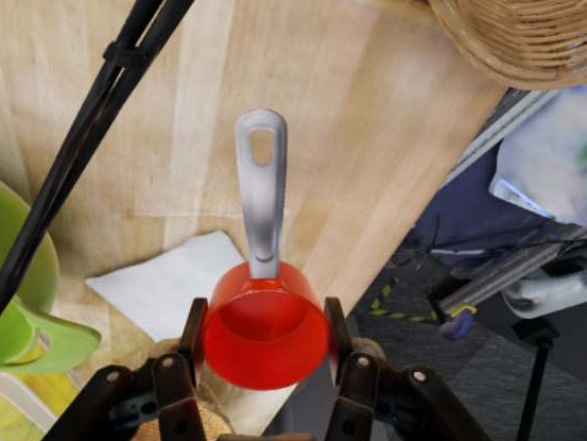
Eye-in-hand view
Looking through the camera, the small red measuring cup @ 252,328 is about 17.3 cm away.
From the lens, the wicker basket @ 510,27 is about 15.6 cm away.
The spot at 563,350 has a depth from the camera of 79.4 cm.
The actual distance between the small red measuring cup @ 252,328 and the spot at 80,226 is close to 18.4 cm.
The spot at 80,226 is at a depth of 24.2 cm.
